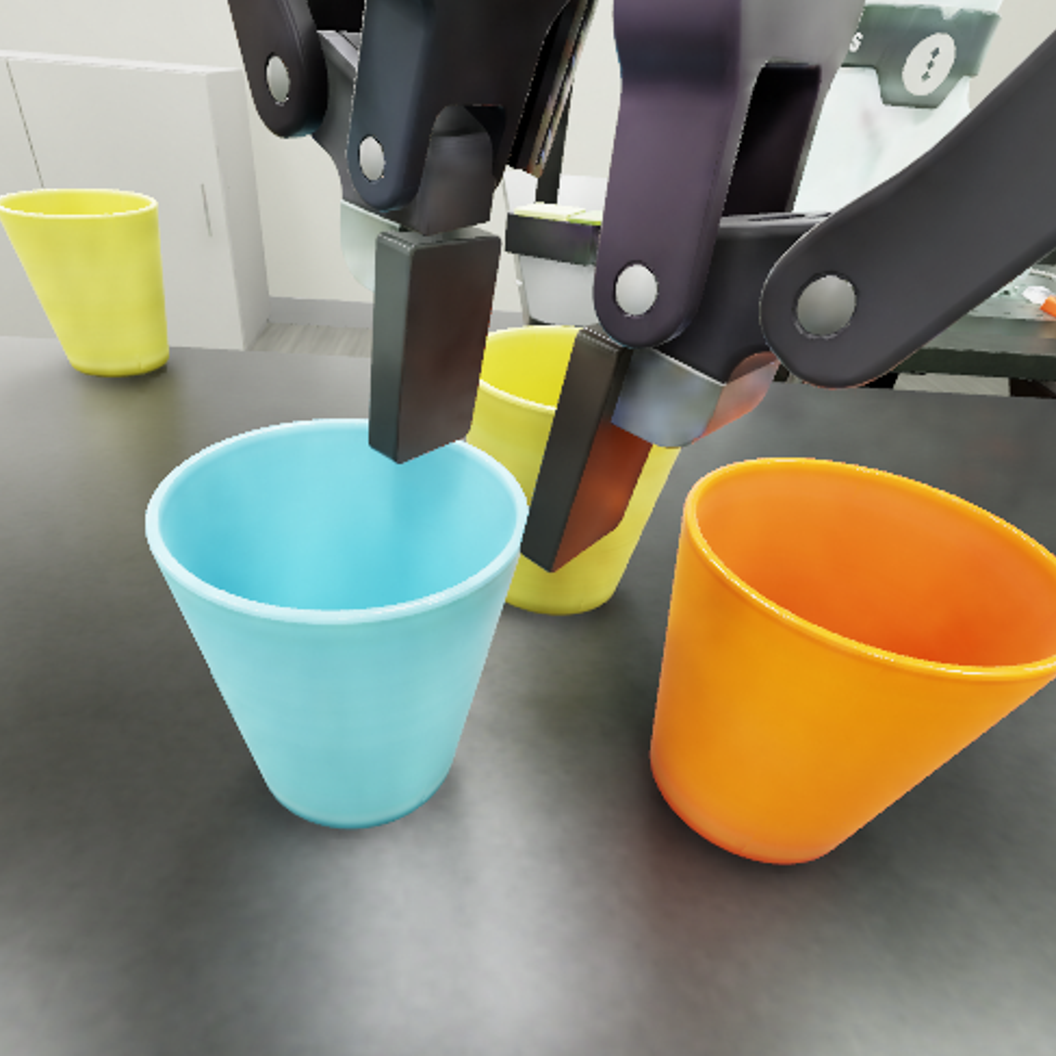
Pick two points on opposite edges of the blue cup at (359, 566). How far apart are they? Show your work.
Real size ≈ 9.3 cm
Edges: (287, 423), (454, 756)
Size in the image = √((454 − 287)² + (756 − 423)²) = 373 px
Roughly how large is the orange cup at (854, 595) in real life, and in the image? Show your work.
Real size ≈ 9.7 cm
Edges: (650, 754), (972, 505)
Size in the image = √((972 − 650)² + (754 − 505)²) = 407 px
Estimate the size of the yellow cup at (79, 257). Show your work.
Real size ≈ 10.4 cm
Edges: (74, 188), (89, 374)
Size in the image = √((89 − 74)² + (374 − 188)²) = 187 px
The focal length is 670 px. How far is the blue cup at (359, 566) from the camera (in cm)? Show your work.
Distance = focal length × real size / size in the image = 670 × 9.3 / 373 = 16.7 cm
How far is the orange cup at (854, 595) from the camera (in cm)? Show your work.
Distance = focal length × real size / size in the image = 670 × 9.7 / 407 = 16.0 cm
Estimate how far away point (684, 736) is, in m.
0.164
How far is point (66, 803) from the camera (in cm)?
17.6
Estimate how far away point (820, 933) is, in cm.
16.1
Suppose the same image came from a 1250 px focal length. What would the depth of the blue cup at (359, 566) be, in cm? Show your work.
Distance = focal length × real size / size in the image = 1250 × 9.3 / 373 = 31.2 cm
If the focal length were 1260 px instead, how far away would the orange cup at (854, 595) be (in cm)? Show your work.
Distance = focal length × real size / size in the image = 1260 × 9.7 / 407 = 30.0 cm
